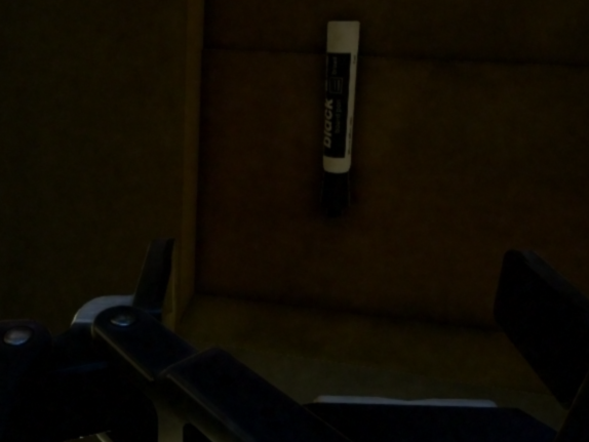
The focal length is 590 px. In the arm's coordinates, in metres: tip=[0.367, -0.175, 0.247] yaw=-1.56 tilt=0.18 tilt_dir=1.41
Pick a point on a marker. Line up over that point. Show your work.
Marker: pixel (342, 84)
Going straight down, the gripper lands at: (332, 118)
Offset right in the image ≈ 0.004 m
Offset up in the image ≈ 0.021 m
Image right, in the arm's axes = (cos(yaw), sin(yaw)) = (cos(-1.56), sin(-1.56)) = (0.011, -1.000)
Image up, in the arm's axes = (-sin(yaw), cos(yaw)) = (1.000, 0.011)
Move = offset right × image right + offset up × image up = 0.004 × (0.011, -1.000) + 0.021 × (1.000, 0.011) = (0.021, -0.004) m
Target = tip + move = (0.367, -0.175) + (0.021, -0.004) = (0.388, -0.179) m
Length of the move = √(0.021² + (-0.004)²) = 0.021 m
Lined up before the move (within 0.02 m)? 0.021 ≥ 0.02, so no
